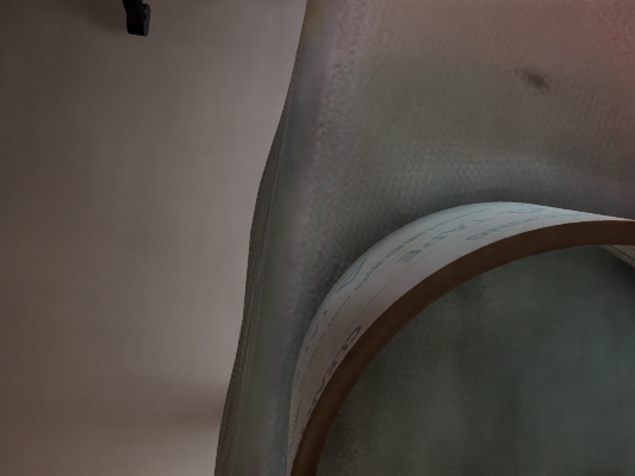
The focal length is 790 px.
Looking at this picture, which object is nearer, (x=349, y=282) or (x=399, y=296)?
(x=399, y=296)

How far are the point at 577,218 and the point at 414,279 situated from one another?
0.022m

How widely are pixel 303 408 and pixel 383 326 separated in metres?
0.020

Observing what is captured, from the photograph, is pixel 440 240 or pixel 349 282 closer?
pixel 440 240

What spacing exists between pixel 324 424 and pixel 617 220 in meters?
0.042

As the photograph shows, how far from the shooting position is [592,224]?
0.093m

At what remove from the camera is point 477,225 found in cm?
11.1

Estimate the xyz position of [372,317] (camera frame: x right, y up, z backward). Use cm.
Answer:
(0.7, -1.0, -9.7)

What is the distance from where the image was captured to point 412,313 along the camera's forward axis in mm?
93

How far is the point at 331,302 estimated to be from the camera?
0.134 metres

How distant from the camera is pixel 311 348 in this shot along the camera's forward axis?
12.7cm

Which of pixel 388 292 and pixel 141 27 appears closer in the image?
pixel 388 292

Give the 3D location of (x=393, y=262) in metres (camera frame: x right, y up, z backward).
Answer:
(0.011, -0.004, -0.117)

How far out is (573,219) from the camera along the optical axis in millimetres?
97

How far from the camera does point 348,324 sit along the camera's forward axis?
10.6 centimetres

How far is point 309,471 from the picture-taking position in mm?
95
